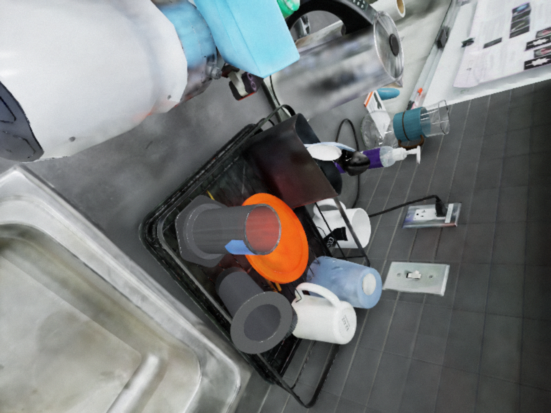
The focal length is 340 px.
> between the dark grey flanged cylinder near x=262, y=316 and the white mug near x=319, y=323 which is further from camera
the white mug
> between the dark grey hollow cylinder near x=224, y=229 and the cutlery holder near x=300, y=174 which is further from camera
the cutlery holder
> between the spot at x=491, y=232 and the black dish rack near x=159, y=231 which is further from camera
the spot at x=491, y=232
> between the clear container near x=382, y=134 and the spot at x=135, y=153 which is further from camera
the clear container near x=382, y=134
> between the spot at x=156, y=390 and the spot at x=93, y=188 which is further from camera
the spot at x=156, y=390
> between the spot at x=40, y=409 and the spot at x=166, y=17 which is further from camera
the spot at x=40, y=409
